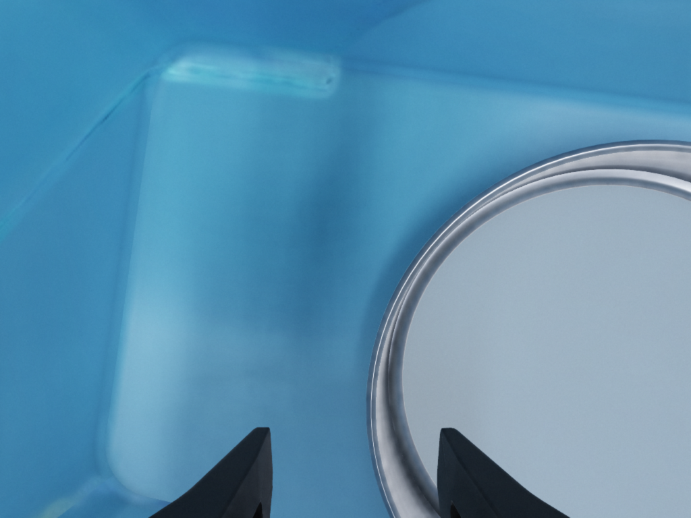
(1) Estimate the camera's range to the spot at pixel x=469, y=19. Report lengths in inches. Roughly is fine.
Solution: 6 inches
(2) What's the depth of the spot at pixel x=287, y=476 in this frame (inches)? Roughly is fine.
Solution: 8 inches
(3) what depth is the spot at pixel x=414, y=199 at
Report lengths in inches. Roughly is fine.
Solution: 8 inches
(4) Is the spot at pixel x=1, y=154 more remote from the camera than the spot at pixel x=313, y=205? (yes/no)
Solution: no
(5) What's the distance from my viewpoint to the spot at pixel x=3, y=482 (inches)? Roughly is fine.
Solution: 7 inches
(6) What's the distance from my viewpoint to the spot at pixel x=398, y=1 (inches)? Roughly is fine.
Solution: 6 inches
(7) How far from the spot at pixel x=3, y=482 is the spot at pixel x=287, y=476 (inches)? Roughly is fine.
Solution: 3 inches
